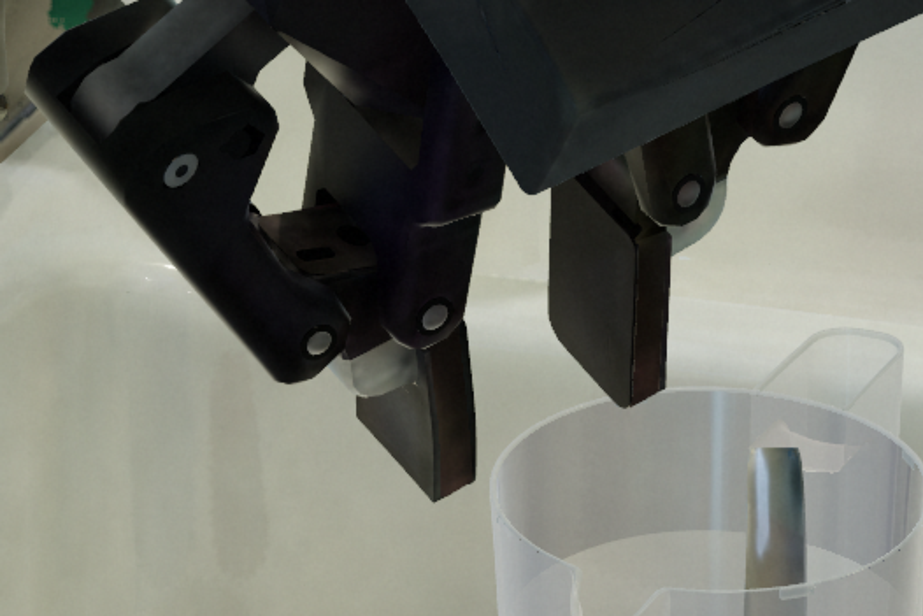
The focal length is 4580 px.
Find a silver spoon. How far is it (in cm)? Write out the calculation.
Pixel: (769, 518)
Endpoints: (746, 518), (805, 518)
Apparent size = 805 - 746 = 59 px
Actual size ≈ 1.8 cm
Depth = focal length × actual size / apparent size = 4580 × 1.8 / 59 = 139.7 cm
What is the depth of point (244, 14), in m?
0.590
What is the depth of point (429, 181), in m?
0.616
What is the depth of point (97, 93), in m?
0.591
